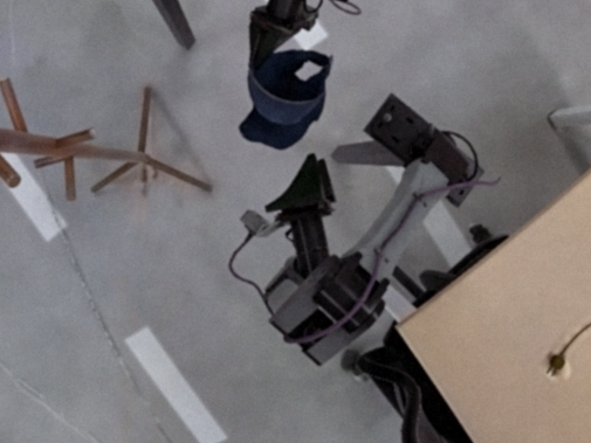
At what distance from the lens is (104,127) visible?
1.87 m

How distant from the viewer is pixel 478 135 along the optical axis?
1.98 meters

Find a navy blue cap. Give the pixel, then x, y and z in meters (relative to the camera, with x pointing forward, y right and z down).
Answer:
(279, 109), at (0.945, -0.025, -0.180)

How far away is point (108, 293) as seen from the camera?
1.93 metres

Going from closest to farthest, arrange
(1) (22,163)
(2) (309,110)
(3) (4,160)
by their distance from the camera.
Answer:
(3) (4,160) < (2) (309,110) < (1) (22,163)

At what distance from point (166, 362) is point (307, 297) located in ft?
4.51

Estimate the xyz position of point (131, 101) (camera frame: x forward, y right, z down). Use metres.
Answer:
(1.869, -0.533, -0.398)

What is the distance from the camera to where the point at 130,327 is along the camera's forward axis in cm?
194.7

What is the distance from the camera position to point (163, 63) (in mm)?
1865

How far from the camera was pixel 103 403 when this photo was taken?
1.97 m

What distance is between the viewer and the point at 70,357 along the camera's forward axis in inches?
76.39

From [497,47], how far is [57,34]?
59.73 inches

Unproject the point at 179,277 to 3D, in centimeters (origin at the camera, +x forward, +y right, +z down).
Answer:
(194.2, -38.4, 18.8)

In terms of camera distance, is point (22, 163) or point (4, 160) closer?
point (4, 160)

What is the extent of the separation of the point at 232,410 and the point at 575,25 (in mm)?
1873

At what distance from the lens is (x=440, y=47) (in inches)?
76.15

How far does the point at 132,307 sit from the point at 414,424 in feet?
3.71

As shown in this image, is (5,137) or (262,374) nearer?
(5,137)
